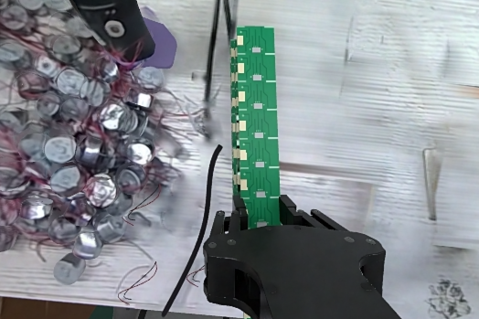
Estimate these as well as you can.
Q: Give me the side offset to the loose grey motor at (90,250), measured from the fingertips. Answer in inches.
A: Left by 5.5 inches.
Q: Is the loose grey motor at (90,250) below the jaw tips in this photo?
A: Yes.
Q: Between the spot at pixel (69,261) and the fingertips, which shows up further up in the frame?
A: The fingertips.
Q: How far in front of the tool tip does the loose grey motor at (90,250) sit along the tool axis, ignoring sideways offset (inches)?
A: Approx. 0.7 inches.
